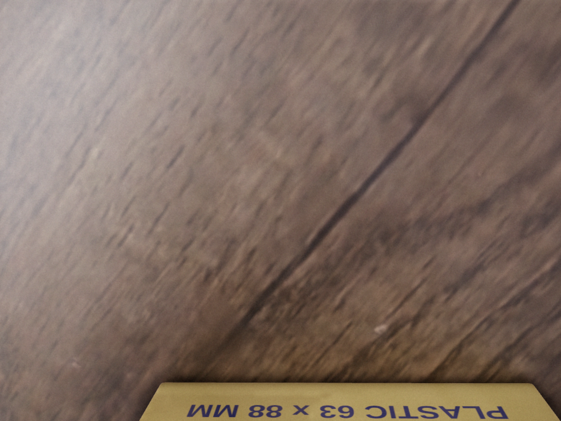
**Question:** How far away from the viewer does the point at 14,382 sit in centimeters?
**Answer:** Roughly 10.2cm.

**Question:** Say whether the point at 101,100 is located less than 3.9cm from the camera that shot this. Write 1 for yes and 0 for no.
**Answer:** 0

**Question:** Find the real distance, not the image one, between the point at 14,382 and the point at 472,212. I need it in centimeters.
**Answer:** 8.7cm

